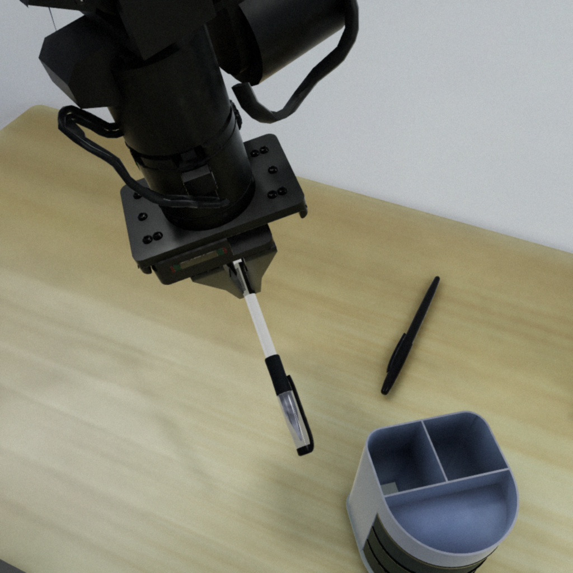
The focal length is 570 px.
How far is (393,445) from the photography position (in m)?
0.382

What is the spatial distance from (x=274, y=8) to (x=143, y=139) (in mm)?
84

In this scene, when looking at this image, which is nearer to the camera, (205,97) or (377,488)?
(205,97)

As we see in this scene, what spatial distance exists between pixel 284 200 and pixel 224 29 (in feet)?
0.310

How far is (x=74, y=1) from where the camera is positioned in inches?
7.68

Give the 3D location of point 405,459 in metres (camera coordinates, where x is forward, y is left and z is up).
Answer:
(0.402, -0.083, -0.121)

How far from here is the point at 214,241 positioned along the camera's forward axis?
0.322 meters

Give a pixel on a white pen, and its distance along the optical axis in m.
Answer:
(275,364), 0.382 m

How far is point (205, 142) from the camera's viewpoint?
28.0 centimetres

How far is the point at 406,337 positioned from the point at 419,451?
0.159 meters

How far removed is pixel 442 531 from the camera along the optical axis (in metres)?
0.337

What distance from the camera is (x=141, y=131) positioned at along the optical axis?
0.869ft

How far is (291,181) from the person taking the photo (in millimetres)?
330

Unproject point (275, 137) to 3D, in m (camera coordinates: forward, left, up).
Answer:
(0.354, 0.007, 0.092)

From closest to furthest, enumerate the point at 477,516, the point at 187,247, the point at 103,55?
the point at 103,55, the point at 187,247, the point at 477,516

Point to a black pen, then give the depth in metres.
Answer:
[398, 358], 0.501 metres

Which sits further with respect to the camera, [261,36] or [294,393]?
[294,393]

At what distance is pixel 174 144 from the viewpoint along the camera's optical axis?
27.0 centimetres
